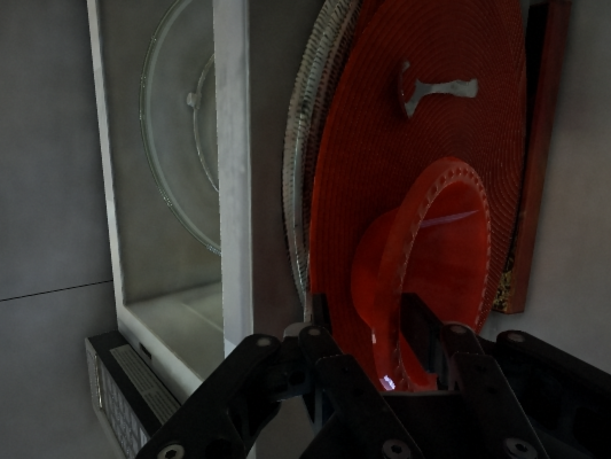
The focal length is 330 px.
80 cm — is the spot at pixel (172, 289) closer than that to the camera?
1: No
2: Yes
2

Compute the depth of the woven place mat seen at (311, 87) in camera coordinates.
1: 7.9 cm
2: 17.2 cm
2

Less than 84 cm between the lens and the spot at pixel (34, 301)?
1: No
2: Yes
2

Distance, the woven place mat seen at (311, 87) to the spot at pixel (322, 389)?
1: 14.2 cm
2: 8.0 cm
1

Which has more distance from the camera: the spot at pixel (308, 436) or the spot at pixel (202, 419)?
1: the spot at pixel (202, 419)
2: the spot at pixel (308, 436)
2

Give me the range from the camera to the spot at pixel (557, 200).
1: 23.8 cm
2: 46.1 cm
2

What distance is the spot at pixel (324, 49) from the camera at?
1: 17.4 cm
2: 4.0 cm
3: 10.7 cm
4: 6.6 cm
1

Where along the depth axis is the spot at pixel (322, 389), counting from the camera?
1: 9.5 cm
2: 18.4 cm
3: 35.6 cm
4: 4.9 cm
1

